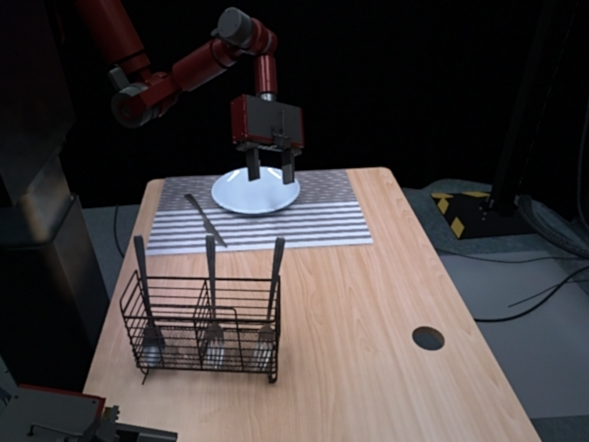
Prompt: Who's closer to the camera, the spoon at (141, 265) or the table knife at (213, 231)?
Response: the spoon

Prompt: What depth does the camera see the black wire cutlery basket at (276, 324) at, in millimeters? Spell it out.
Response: five hundred ninety-seven millimetres

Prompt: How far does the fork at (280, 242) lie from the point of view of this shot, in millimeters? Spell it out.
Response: six hundred thirty-nine millimetres

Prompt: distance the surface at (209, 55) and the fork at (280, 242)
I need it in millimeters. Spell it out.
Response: four hundred ninety-one millimetres

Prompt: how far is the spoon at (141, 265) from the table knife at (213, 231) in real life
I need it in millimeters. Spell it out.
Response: three hundred ten millimetres

